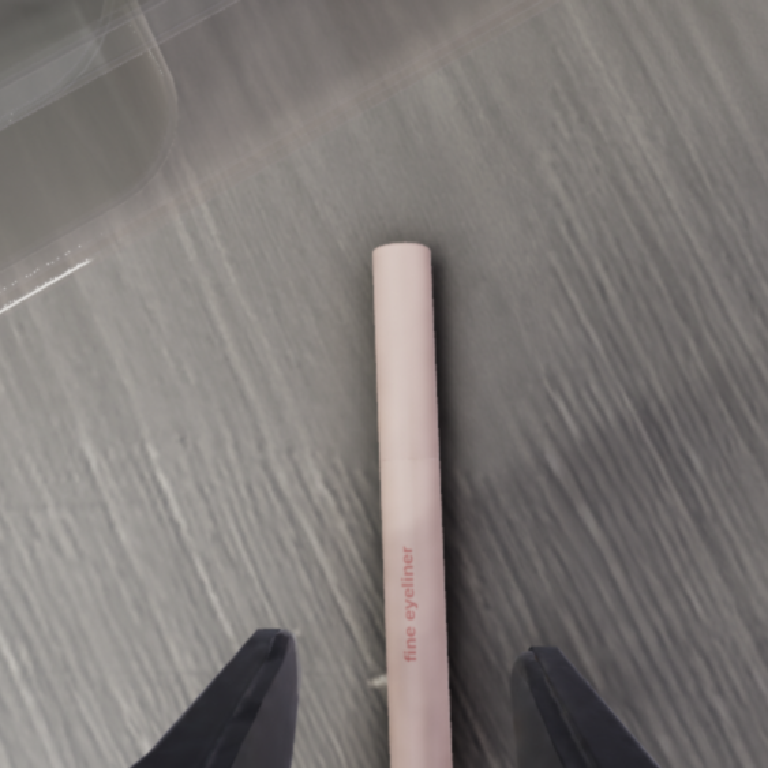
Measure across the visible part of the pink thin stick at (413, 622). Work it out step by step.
Actual size ~ 1.2 cm
Endpoints: (386, 623), (445, 621)
Size in the image = sqrt((445 - 386)**2 + (623 - 621)**2) = 59 px
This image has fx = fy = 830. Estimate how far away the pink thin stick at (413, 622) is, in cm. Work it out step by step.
Distance from the camera = focal length * actual size / size in the image = 830 * 1.2 / 59 = 16.9 cm
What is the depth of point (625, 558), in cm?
17.6
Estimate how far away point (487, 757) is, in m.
0.171
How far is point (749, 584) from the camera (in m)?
0.177
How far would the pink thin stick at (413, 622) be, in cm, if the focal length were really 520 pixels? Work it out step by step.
Distance from the camera = focal length * actual size / size in the image = 520 * 1.2 / 59 = 10.6 cm
